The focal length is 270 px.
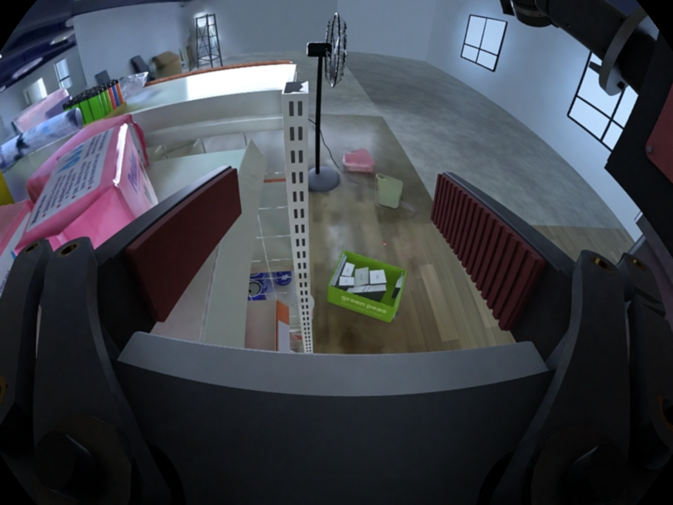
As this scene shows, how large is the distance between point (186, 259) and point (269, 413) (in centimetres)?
6.2

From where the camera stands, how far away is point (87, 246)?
3.5 cm

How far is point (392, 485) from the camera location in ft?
0.049

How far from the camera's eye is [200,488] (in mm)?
13

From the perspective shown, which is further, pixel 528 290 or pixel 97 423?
pixel 528 290

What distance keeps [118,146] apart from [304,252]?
36.7 cm

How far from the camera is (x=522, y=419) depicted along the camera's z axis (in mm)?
18

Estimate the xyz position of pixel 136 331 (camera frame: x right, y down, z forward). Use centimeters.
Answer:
(-4.6, 1.8, 4.8)

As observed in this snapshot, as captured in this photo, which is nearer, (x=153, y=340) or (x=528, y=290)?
(x=153, y=340)

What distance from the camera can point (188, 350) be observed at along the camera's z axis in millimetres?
26

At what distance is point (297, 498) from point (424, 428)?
0.012 meters

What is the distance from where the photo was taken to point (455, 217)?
9.0 cm

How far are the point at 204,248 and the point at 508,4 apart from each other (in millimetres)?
627

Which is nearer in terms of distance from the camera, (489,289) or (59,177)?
(489,289)

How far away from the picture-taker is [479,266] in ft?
0.236

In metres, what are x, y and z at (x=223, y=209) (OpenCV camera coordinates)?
(-0.042, -0.016, 0.094)

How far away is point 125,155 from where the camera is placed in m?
0.134
